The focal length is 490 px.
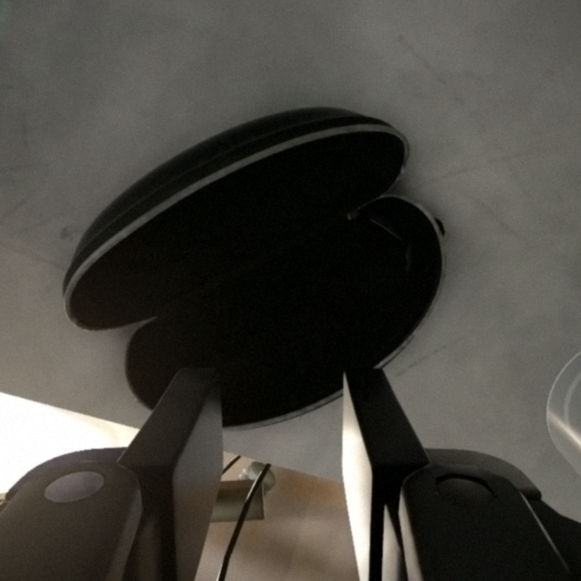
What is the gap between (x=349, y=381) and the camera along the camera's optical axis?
3.22 inches

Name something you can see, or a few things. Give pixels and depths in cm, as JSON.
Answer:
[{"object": "black glasses case", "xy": [219, 255], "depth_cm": 23.2}]

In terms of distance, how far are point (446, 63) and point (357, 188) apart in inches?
2.93

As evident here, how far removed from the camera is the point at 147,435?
0.06m

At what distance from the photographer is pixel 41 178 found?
242mm

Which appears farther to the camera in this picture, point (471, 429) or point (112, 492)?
point (471, 429)

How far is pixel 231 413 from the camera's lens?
23.3 cm

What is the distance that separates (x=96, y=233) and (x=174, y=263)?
5.5cm

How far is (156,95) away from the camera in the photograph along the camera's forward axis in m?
0.24

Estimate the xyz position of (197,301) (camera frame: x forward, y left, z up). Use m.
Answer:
(0.235, 0.045, -0.005)

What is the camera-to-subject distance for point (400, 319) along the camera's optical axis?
0.23 meters

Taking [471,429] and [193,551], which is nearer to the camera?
[193,551]

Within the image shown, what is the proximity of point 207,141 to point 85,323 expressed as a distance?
99mm

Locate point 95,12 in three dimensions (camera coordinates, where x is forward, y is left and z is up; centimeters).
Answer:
(22.9, 9.0, 12.8)

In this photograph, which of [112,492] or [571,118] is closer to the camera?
[112,492]

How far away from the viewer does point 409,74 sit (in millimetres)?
236

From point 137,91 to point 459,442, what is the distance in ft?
0.82

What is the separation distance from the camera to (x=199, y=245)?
0.23 metres
